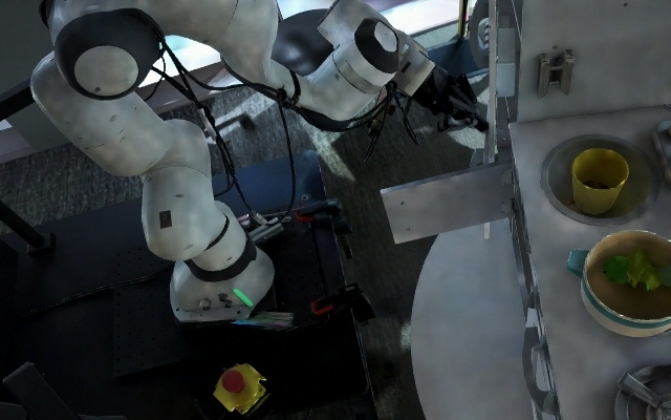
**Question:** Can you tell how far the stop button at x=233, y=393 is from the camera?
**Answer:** 45.5 inches

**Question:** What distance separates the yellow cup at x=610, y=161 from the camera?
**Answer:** 36.9 inches

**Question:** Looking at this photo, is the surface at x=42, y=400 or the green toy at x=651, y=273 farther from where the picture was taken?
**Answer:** The green toy at x=651, y=273

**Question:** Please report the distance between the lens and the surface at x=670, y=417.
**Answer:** 28.6 inches

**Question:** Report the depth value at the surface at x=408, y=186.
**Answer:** 43.6 inches

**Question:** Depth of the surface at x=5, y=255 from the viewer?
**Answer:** 56.9 inches

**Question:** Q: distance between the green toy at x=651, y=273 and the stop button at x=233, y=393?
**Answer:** 29.1 inches

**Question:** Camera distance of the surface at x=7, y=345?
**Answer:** 53.8 inches

